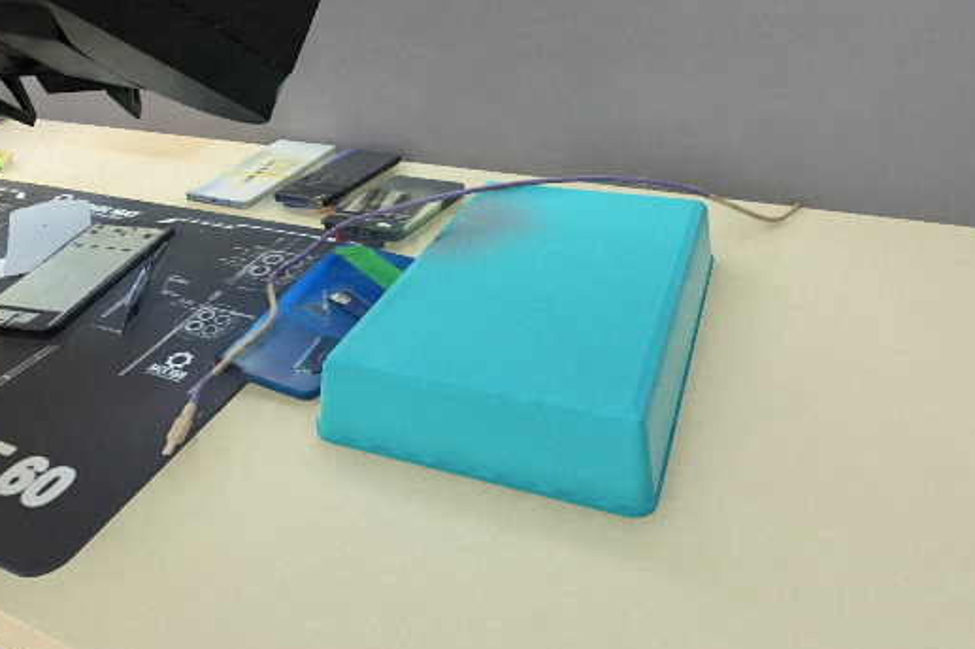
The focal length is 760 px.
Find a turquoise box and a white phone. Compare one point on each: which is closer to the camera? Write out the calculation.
Turquoise box: pixel (513, 317), depth ≈ 41.5 cm
White phone: pixel (268, 178), depth ≈ 73.5 cm
Comparison: 41.5 < 73.5
Closer to the camera: turquoise box
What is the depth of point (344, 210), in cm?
64.0
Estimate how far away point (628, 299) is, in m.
0.424
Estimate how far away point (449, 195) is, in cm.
56.7
